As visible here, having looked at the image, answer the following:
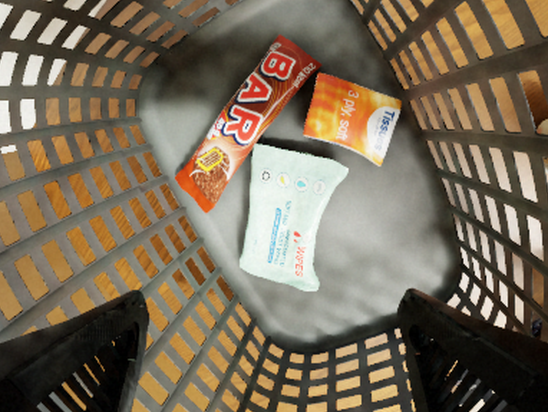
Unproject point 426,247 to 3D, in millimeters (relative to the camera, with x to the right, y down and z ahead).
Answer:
(153, 43, 258)

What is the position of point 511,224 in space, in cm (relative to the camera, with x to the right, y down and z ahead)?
(27.8, 2.4, 25.6)

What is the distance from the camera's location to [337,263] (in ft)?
0.93

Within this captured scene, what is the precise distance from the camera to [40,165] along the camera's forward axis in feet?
1.21

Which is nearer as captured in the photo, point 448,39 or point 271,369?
point 448,39

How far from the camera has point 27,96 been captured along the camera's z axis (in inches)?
5.59

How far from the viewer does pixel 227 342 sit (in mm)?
384

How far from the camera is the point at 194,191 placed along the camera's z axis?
274 millimetres

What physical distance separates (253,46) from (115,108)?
198mm

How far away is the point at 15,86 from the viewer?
0.421ft

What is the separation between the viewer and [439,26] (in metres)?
0.21

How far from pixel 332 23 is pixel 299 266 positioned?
0.22 metres

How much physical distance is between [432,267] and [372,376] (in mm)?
212

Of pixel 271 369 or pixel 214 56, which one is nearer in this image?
pixel 214 56

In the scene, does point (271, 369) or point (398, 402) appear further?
point (271, 369)

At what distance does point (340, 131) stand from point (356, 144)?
0.054ft

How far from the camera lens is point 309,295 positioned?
299mm
